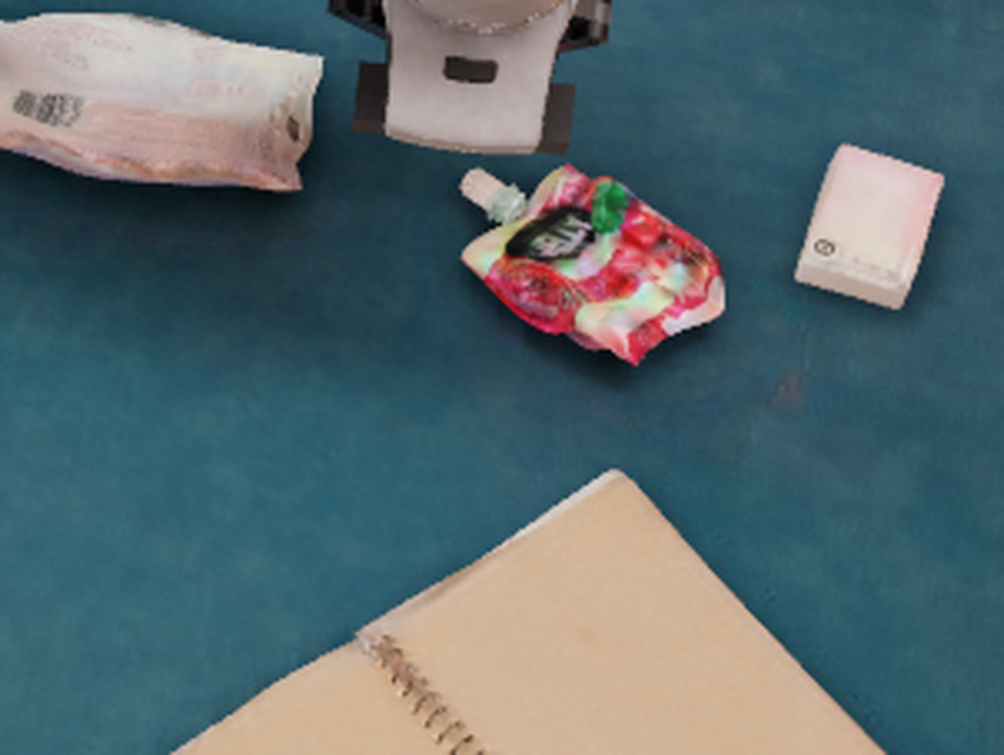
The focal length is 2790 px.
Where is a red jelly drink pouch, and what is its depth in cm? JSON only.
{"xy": [623, 301], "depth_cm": 131.3}
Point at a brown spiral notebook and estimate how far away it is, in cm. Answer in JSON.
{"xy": [603, 746], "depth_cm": 120.8}
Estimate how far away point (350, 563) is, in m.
1.27
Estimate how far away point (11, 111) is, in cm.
137.1
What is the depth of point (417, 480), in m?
1.29
